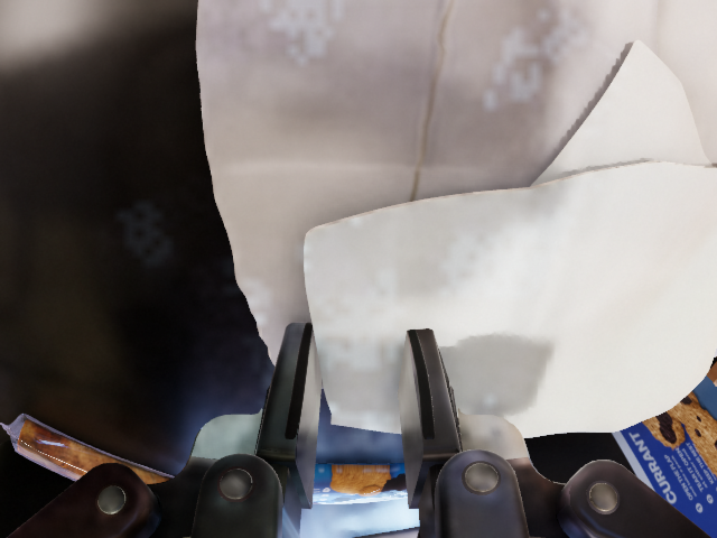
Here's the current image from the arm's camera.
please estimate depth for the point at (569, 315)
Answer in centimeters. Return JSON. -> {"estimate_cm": 8.5}
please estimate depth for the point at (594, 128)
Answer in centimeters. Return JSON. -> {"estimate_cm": 5.8}
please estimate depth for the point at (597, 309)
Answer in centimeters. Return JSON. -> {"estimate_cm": 8.7}
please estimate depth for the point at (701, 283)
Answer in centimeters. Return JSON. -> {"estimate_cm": 9.1}
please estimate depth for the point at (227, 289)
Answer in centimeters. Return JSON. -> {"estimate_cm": 10.8}
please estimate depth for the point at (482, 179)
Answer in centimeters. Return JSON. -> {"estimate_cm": 6.8}
